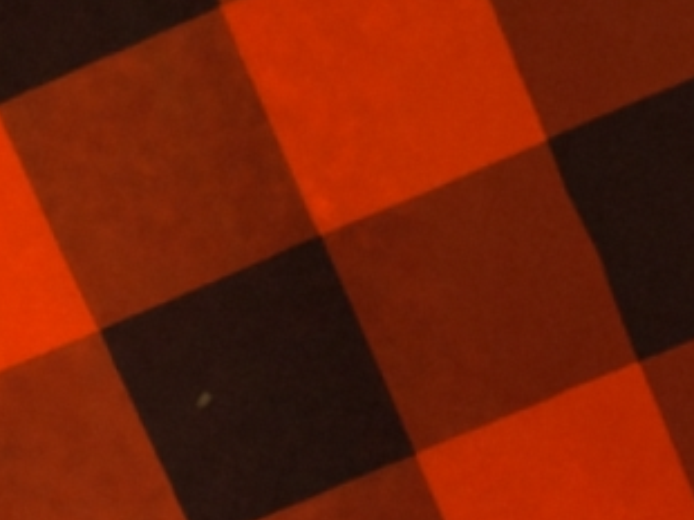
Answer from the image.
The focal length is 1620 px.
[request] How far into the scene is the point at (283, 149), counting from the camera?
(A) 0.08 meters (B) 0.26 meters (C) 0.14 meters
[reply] (B)
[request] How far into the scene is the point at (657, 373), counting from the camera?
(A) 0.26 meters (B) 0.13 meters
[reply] (A)
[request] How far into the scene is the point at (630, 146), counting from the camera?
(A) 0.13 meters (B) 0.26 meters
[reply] (B)
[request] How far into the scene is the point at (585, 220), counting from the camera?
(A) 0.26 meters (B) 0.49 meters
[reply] (A)
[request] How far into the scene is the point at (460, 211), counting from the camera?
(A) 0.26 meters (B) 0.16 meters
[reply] (A)
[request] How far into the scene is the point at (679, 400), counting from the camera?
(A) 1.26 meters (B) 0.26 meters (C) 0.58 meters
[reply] (B)
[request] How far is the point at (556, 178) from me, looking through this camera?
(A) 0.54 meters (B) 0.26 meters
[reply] (B)
